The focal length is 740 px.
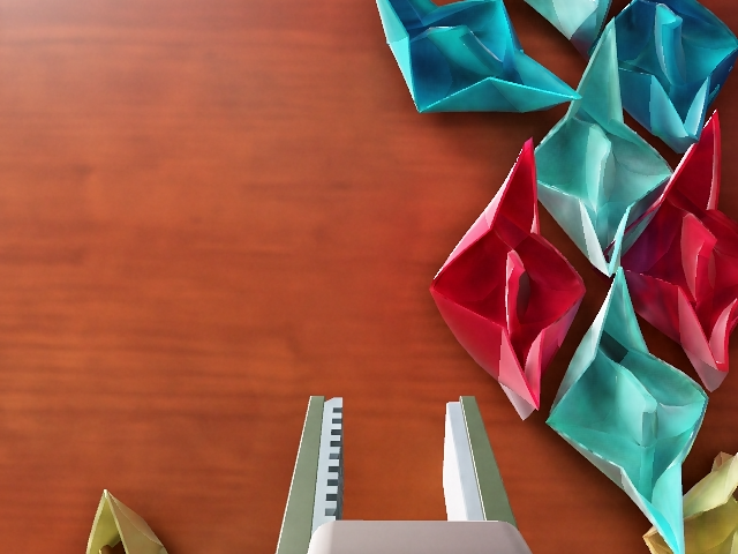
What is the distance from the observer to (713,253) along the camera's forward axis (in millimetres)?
218

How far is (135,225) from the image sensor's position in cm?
23.6

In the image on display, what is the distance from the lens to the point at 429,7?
0.739 ft

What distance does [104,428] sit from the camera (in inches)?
8.83

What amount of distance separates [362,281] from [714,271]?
0.338 ft

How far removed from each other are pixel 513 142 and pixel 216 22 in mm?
106

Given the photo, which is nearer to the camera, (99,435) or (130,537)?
(130,537)

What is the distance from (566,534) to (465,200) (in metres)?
0.106

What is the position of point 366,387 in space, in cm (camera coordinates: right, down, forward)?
(-0.1, 3.4, 22.7)

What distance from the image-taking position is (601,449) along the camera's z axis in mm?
211

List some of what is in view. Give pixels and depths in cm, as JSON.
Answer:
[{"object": "pale aqua paper boat", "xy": [586, 143], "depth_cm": 22.4}, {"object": "red paper boat", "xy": [504, 270], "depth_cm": 21.6}, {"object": "blue paper boat", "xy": [467, 70], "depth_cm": 23.1}]

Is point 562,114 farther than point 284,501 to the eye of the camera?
Yes

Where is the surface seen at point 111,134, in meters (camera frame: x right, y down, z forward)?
(-0.084, -0.046, 0.241)

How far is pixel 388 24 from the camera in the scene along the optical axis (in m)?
0.232

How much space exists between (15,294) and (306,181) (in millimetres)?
97

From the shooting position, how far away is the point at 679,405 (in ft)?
0.688

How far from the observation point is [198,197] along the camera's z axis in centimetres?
23.7

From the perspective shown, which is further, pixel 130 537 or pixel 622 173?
pixel 622 173
